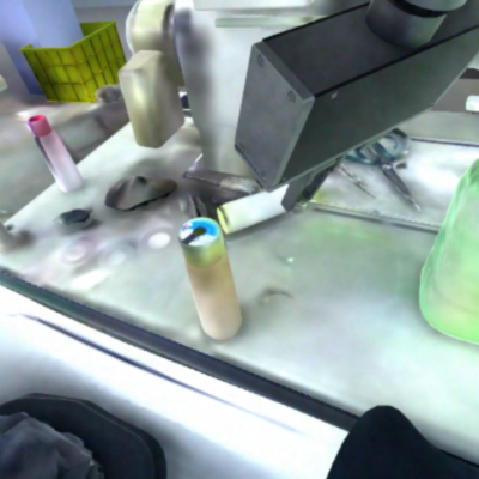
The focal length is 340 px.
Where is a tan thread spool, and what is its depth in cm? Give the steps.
Location: (216, 271)
Edges: (190, 284), (232, 273)
Apparent size = √((232 − 190)² + (284 − 273)²) = 43 px
True size ≈ 3.3 cm
Distance from the camera = focal length × true size / apparent size = 340 × 3.3 / 43 = 26.1 cm
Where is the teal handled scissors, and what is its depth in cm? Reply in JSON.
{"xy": [388, 169], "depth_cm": 43.3}
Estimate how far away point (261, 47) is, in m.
0.16
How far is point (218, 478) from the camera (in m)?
0.42
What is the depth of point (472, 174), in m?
0.23
